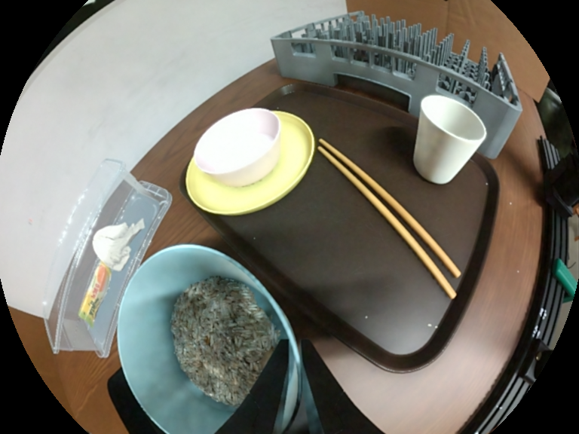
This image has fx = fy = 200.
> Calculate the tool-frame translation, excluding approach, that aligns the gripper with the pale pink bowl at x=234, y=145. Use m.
0.087 left, 0.108 up
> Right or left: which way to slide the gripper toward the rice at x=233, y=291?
left
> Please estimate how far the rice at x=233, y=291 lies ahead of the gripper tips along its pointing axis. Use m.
0.037
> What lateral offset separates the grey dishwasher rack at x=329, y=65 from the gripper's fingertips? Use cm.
7.3 right
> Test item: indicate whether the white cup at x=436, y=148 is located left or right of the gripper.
right
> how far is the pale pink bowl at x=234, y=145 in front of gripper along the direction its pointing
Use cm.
24.9
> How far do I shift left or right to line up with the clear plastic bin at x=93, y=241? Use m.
0.255 left
